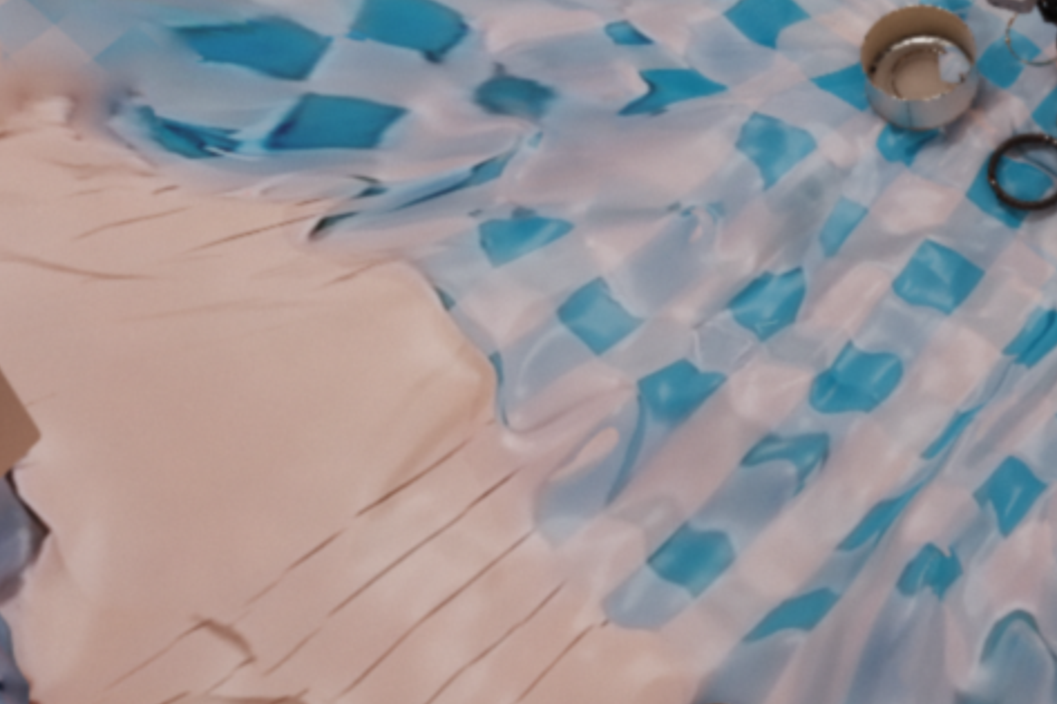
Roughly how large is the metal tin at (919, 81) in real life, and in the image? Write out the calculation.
Physical size ≈ 11.3 cm
Endpoints: (919, 4), (919, 129)
Size in the image = 129 - 4 = 125 px
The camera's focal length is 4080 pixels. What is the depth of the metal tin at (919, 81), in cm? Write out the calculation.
Depth = focal length × physical size / size in the image = 4080 × 11.3 / 125 = 368.8 cm
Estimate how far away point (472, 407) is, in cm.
356.3
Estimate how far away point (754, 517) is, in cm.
351.5
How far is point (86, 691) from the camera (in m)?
3.51
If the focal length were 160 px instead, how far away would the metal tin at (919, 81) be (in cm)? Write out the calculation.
Depth = focal length × physical size / size in the image = 160 × 11.3 / 125 = 14.5 cm
